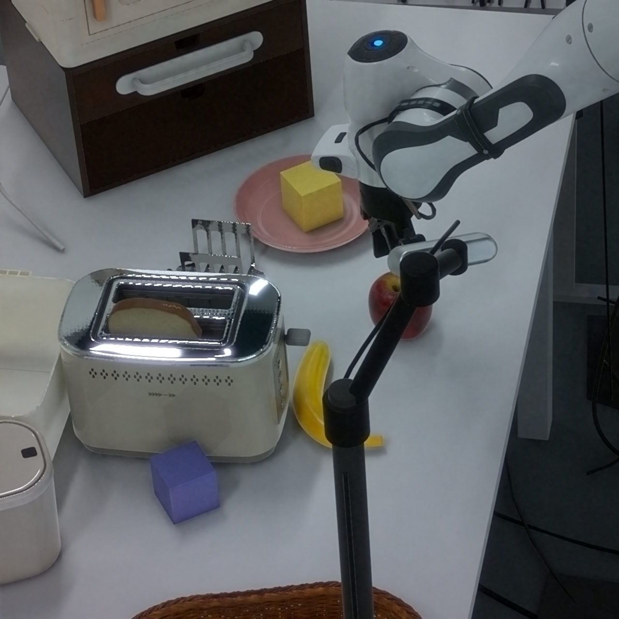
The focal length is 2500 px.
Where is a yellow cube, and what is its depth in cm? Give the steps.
Location: (318, 196)
Opposite edges: (300, 164), (324, 224)
Size in pixels = √((324 - 300)² + (224 - 164)²) = 65 px
Real size ≈ 8.5 cm
Distance from the camera = focal length · real size / size in pixels = 2500 · 8.5 / 65 = 326.9 cm
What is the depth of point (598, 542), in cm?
385.9
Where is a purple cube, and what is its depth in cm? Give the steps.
Location: (195, 495)
Opposite edges: (172, 448), (197, 515)
Size in pixels = √((197 - 172)² + (515 - 448)²) = 72 px
Real size ≈ 8.3 cm
Distance from the camera = focal length · real size / size in pixels = 2500 · 8.3 / 72 = 288.2 cm
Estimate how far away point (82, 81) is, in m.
3.235
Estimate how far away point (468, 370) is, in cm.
305.4
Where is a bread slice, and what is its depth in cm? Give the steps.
Location: (142, 317)
Opposite edges: (109, 315), (195, 320)
Size in pixels = √((195 - 109)² + (320 - 315)²) = 86 px
Real size ≈ 9.9 cm
Distance from the camera = focal length · real size / size in pixels = 2500 · 9.9 / 86 = 287.8 cm
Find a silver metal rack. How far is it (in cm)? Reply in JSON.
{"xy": [216, 260], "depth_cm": 315.0}
